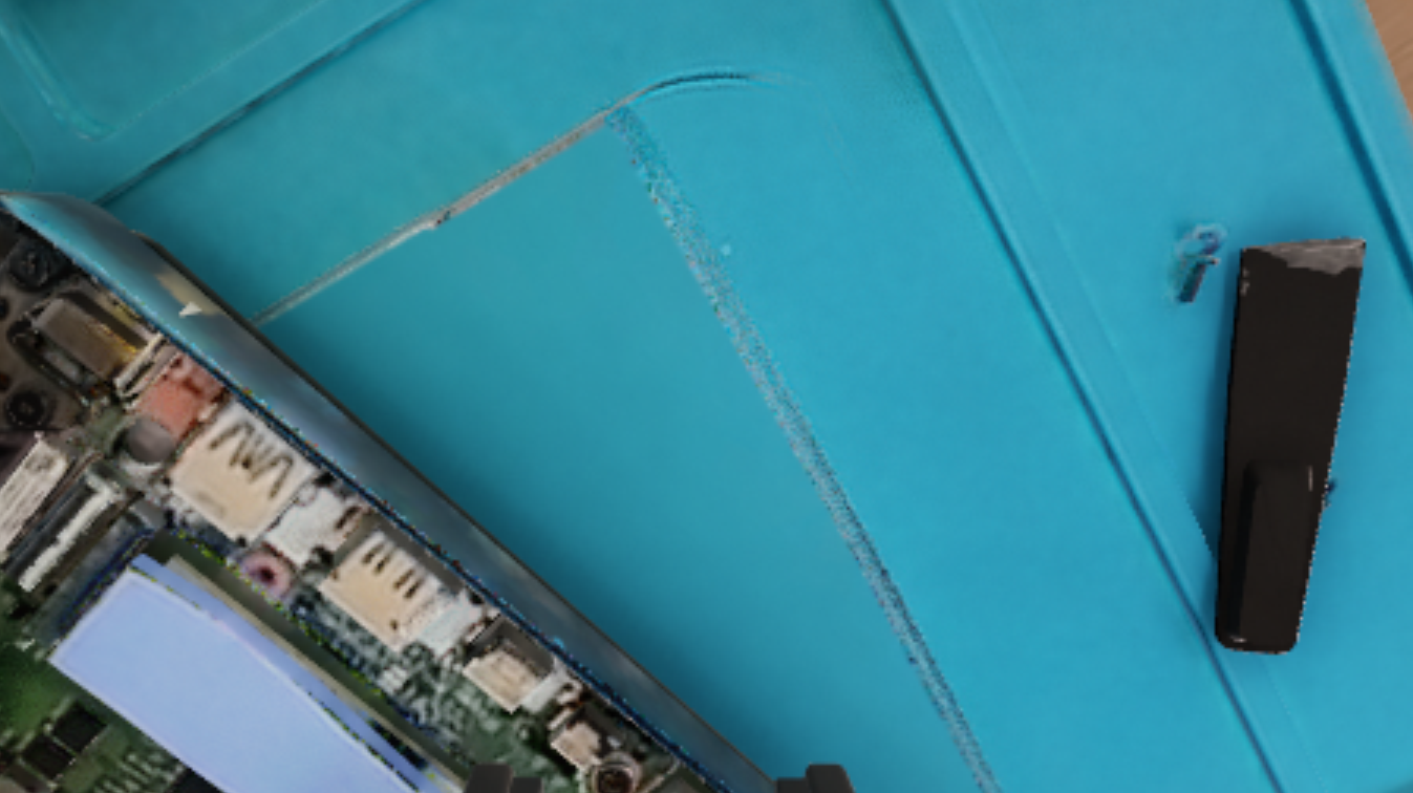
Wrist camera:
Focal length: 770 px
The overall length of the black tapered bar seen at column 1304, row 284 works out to 5.9 cm.
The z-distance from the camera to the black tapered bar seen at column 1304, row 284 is 10.6 cm.
